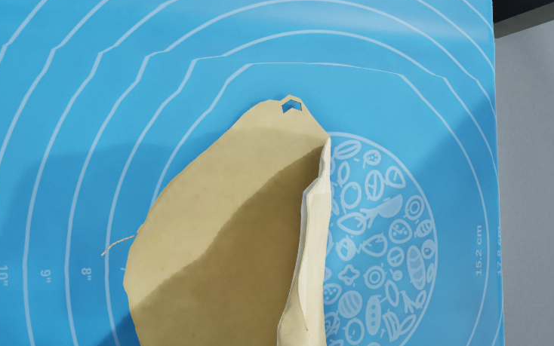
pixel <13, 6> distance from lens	19.9 cm
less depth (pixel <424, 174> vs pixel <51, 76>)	pixel <51, 76>
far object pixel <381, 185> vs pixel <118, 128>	pixel <381, 185>
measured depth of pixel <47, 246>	19.9 cm
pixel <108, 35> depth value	21.2 cm
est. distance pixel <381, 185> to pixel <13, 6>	15.0 cm
